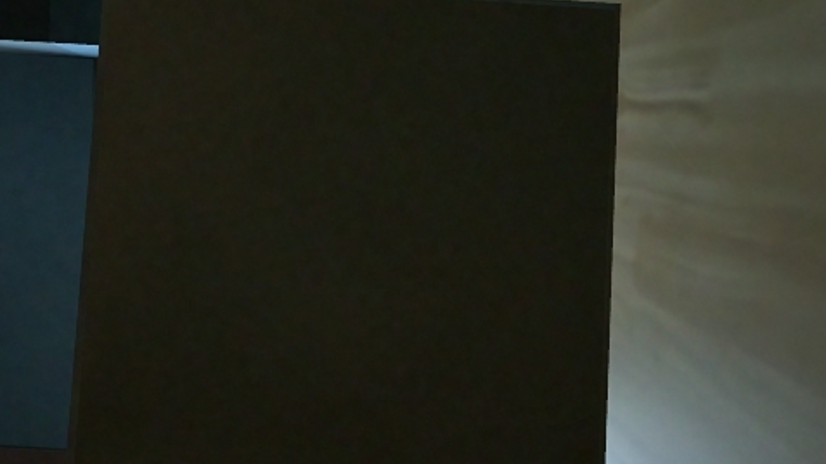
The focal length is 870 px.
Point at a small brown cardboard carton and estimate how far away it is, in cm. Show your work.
Pixel: (400, 224)
Edges: (67, 426), (605, 462)
Apparent size = sqrt((605 - 67)**2 + (462 - 426)**2) = 539 px
Actual size ~ 8.4 cm
Distance from the camera = focal length * actual size / apparent size = 870 * 8.4 / 539 = 13.6 cm
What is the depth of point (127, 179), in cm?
13.8
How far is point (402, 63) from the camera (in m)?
0.140
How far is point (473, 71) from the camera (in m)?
0.140
